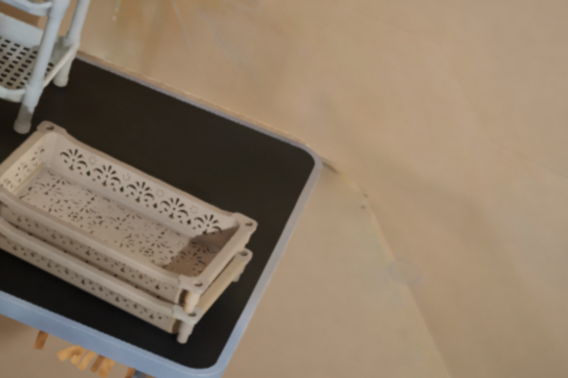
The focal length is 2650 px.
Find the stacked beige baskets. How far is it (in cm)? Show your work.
Location: (238, 237)
Edge pixels: (3, 160), (223, 268)
Size in the image = √((223 − 3)² + (268 − 160)²) = 245 px
Physical size ≈ 31.8 cm
Depth = focal length × physical size ÷ size in the image = 2650 × 31.8 ÷ 245 = 344.0 cm
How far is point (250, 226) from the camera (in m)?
3.440
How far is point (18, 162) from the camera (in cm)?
341.2
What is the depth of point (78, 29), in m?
3.715
